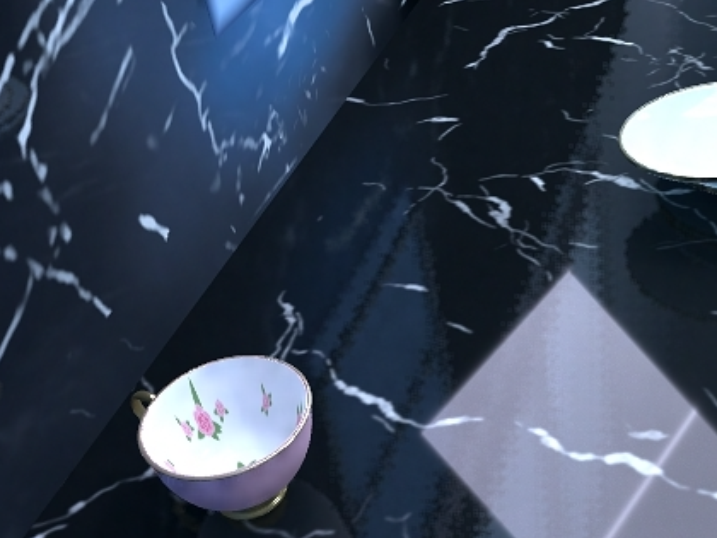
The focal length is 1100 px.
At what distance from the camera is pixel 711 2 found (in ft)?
3.43

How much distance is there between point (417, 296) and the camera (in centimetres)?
75.3

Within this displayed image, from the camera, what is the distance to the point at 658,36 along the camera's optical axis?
1.01 meters

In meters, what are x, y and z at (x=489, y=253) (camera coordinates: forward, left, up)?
(0.778, -0.093, 0.011)

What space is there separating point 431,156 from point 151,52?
0.27 meters

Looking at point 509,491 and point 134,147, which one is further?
point 134,147

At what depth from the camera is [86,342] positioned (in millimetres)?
679

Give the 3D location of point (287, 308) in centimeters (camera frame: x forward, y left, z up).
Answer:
(76.9, 4.9, -2.7)

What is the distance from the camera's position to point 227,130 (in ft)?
2.68

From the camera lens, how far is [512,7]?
111.8 cm

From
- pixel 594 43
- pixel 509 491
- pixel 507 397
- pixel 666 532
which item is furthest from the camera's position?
pixel 594 43

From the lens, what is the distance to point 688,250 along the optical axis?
738 mm

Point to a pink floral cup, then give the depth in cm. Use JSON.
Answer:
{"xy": [198, 443], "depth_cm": 63.8}

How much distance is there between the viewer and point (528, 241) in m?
0.78

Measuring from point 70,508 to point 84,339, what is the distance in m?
0.10

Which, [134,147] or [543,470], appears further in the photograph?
[134,147]

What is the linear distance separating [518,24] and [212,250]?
1.460 feet

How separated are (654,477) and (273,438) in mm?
214
